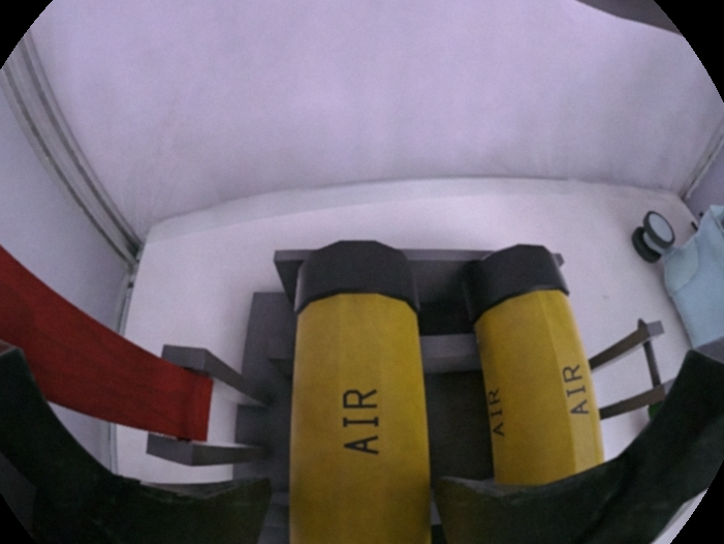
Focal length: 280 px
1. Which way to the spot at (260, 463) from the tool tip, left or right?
Left.
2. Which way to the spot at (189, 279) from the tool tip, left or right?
Left.
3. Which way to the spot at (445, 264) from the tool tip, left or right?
Right.
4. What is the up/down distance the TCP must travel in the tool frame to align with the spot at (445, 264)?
Up by 3 inches.
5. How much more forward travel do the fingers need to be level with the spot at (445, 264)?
3 inches.
